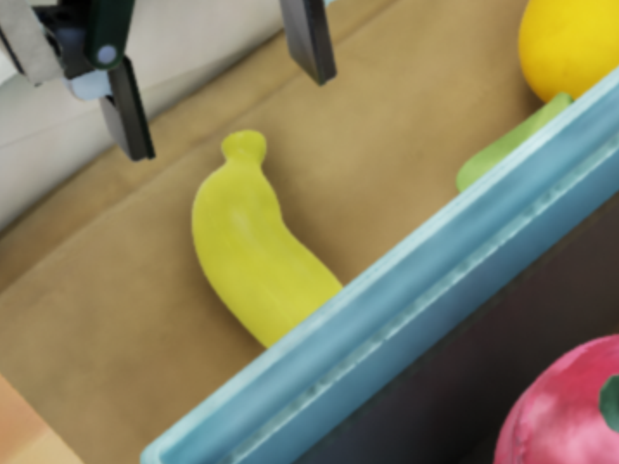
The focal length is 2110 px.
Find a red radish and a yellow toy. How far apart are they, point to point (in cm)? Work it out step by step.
Red radish: at (597, 437), depth ~ 37.6 cm
Yellow toy: at (236, 206), depth ~ 67.2 cm
Gap in the image plane ~ 9.4 cm
Depth gap = 67.2 - 37.6 = 29.6 cm
Straight-line distance = sqrt(gap in the image plane**2 + depth gap**2) = sqrt(9.4**2 + 29.6**2) = 31.1 cm
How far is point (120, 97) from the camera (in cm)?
61.5
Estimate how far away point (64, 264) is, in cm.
69.5
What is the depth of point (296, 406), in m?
0.396
